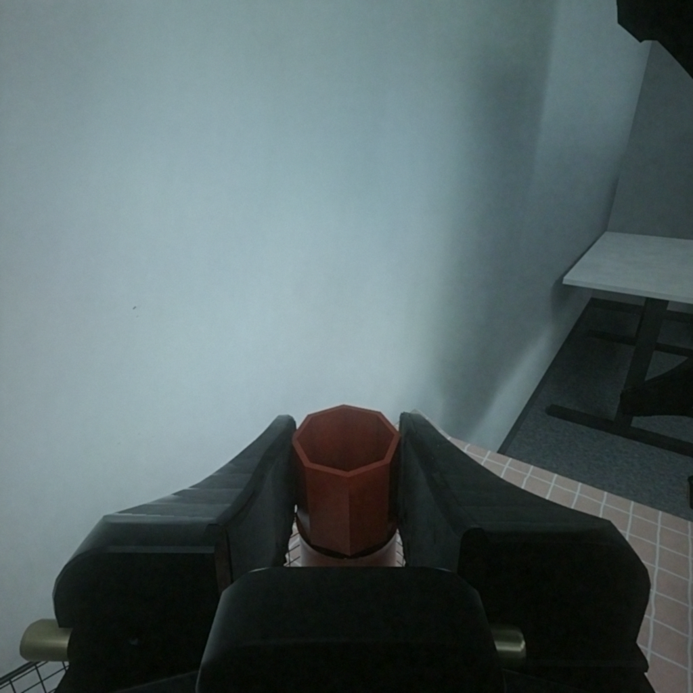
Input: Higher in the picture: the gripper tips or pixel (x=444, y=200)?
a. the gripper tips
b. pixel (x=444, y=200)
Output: b
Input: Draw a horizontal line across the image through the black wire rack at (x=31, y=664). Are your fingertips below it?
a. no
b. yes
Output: a
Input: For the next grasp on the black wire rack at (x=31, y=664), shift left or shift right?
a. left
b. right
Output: a
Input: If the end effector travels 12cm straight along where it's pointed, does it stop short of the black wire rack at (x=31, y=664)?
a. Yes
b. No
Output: b
